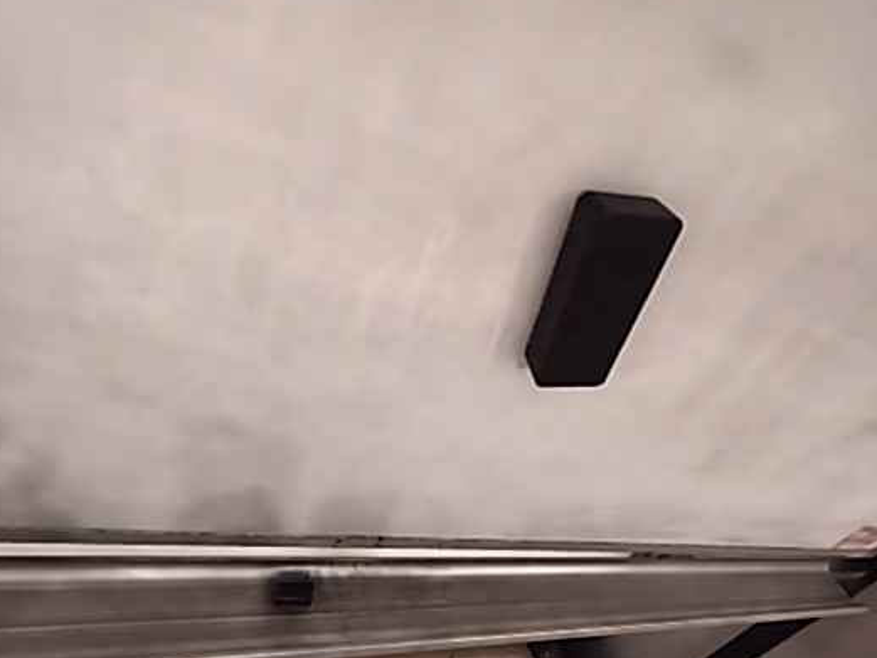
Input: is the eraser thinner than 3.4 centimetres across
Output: nope
